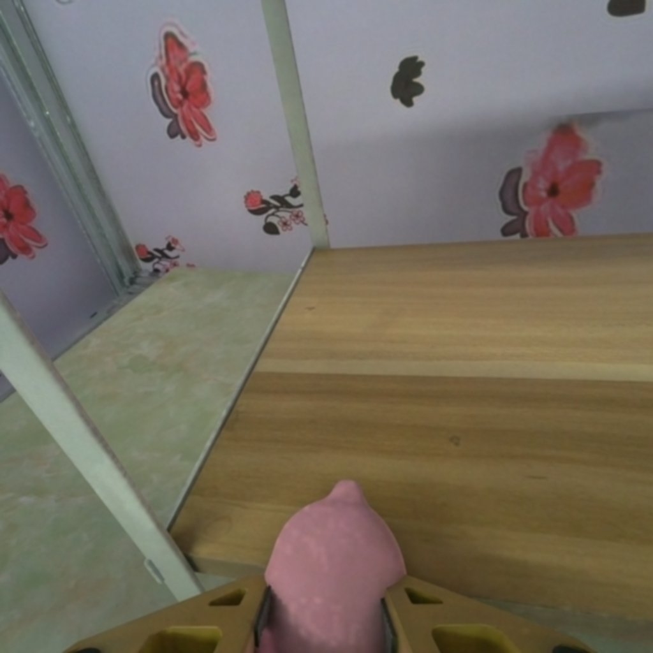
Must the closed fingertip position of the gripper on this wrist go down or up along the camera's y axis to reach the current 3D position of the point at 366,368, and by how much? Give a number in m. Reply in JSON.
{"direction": "up", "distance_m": 0.038}

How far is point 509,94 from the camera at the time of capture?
39.9 centimetres

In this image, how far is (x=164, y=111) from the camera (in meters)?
0.54

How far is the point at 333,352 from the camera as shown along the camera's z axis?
192 mm

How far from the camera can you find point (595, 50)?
1.179 feet

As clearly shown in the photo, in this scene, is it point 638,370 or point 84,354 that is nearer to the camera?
point 638,370

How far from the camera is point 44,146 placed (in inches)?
23.26

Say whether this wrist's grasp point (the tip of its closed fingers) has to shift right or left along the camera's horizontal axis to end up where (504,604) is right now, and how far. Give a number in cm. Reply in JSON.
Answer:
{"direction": "right", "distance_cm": 4.2}

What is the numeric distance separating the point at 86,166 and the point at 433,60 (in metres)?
0.49

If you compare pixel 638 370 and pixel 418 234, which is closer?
pixel 638 370

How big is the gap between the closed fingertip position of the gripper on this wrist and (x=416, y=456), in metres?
0.06

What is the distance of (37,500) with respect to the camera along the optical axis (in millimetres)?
355

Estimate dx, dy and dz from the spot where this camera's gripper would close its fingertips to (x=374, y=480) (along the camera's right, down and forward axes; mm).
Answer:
(14, -8, 46)

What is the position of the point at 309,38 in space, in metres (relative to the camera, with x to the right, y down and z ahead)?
(-0.017, -0.284, 0.434)

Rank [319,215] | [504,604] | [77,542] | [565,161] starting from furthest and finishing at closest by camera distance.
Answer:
[565,161] → [77,542] → [319,215] → [504,604]

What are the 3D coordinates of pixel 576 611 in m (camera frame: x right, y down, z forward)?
(0.057, 0.065, 0.100)

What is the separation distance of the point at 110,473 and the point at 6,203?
2.003 ft

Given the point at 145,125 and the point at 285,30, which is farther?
the point at 145,125

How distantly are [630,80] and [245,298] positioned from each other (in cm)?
44.4

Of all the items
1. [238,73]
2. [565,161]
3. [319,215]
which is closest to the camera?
[319,215]

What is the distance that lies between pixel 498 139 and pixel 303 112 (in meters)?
0.26

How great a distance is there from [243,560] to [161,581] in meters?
0.03

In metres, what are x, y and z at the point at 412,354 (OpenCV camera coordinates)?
(0.036, 0.012, 0.183)

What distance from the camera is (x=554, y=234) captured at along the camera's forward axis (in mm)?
452

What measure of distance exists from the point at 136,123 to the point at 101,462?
23.04 inches

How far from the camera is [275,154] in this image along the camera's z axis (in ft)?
1.70

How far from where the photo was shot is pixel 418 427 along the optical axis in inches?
5.94
